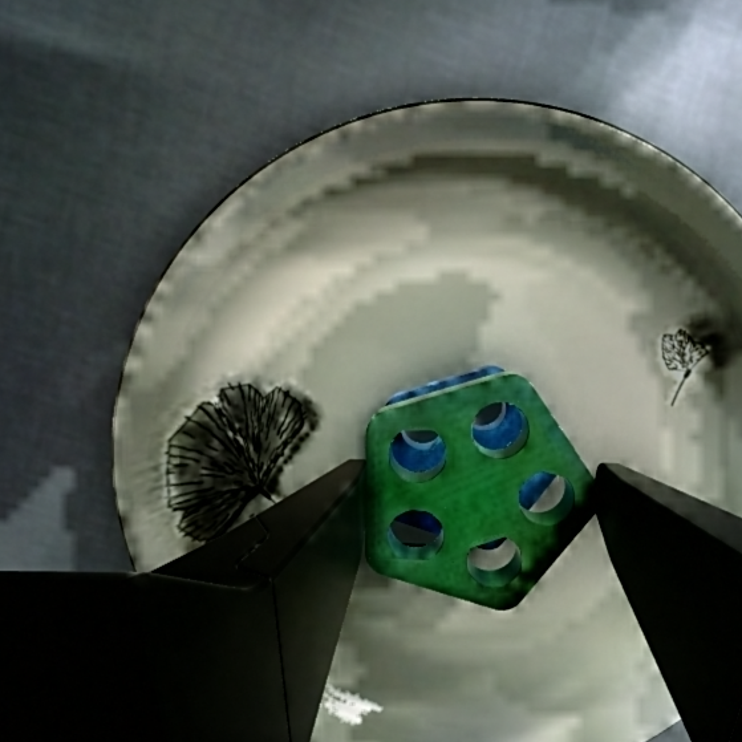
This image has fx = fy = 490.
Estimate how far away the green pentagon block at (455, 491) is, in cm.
10.5
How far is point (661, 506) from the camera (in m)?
0.08
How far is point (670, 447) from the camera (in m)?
0.14
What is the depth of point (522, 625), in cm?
15.3
